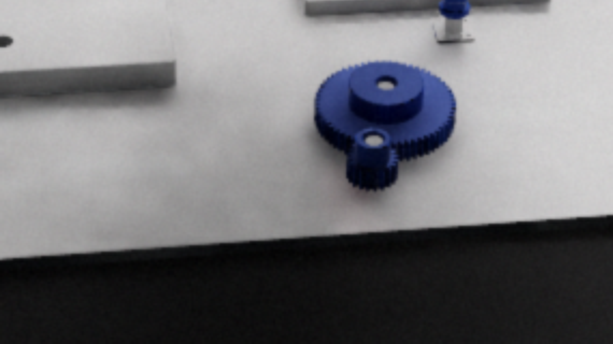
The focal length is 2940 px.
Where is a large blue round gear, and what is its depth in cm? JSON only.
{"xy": [338, 106], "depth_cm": 129.0}
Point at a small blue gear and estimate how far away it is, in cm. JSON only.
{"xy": [377, 175], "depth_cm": 125.4}
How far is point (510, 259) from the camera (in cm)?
123.8
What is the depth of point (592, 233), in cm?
125.6
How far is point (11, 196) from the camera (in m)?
1.239
